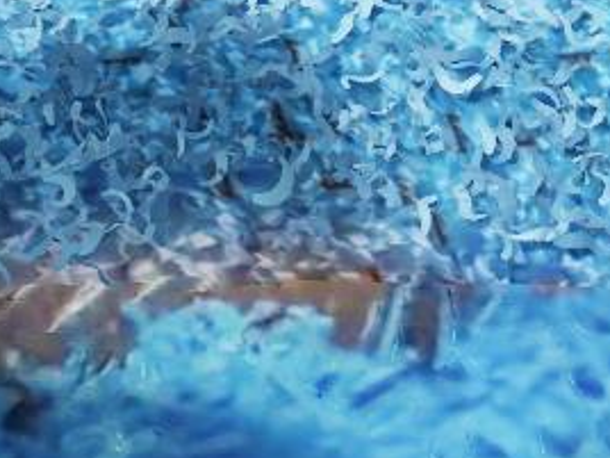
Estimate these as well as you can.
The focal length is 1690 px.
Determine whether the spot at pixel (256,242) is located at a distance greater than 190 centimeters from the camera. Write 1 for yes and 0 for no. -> 0
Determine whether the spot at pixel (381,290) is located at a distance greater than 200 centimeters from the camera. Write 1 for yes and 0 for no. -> 0
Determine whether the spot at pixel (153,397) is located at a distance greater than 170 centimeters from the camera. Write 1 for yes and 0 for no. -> 0
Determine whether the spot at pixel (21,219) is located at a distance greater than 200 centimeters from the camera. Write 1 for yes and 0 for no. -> 0
